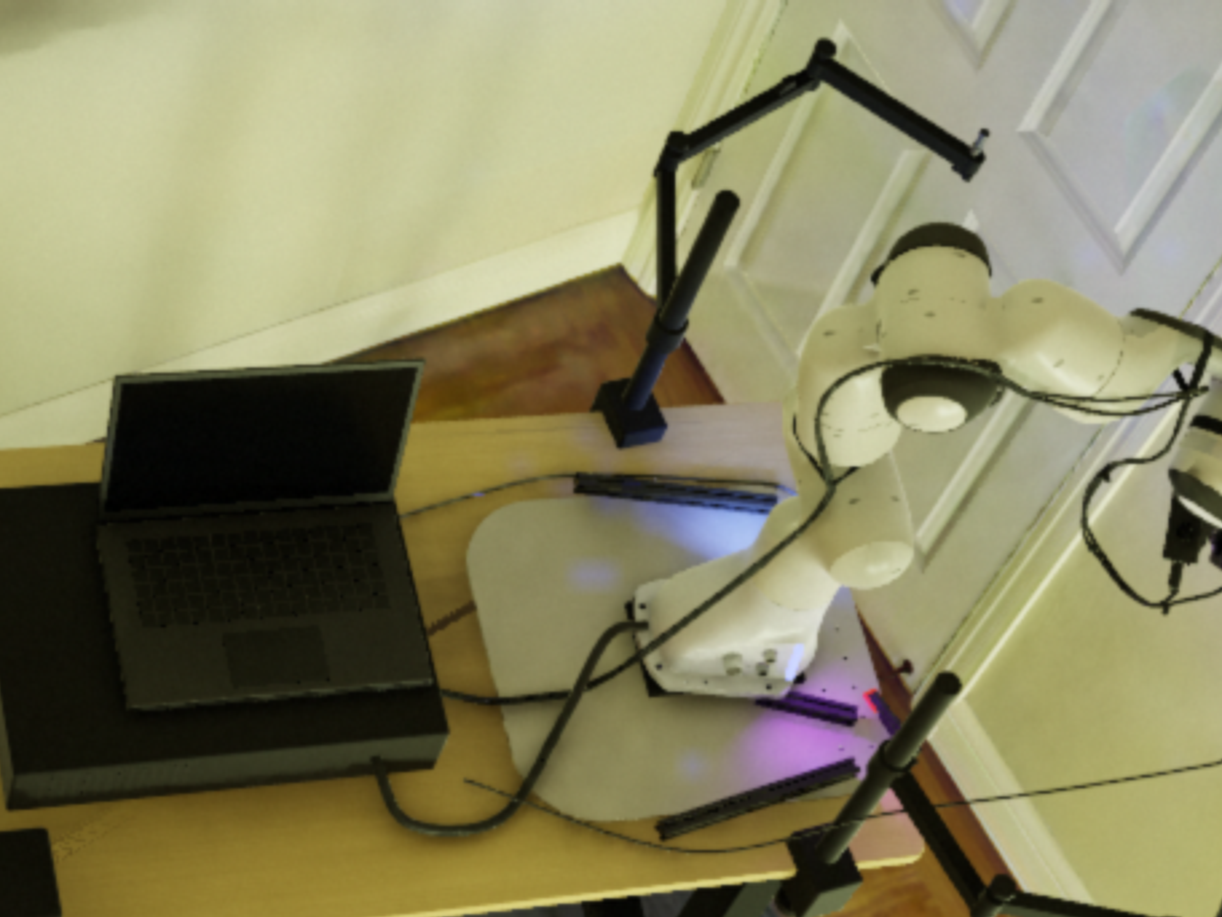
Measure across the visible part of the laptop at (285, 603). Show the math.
Physical size ≈ 34.0 cm
Edge pixels: (110, 619), (412, 592)
Size in the image = √((412 − 110)² + (619 − 592)²) = 303 px
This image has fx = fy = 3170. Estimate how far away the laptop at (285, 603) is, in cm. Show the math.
Distance = focal length × physical size ÷ size in the image = 3170 × 34.0 ÷ 303 = 355.7 cm
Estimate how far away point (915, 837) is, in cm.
365.6
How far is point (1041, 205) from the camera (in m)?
4.188
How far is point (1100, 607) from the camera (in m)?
4.375
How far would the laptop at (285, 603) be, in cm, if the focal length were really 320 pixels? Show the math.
Distance = focal length × physical size ÷ size in the image = 320 × 34.0 ÷ 303 = 35.9 cm
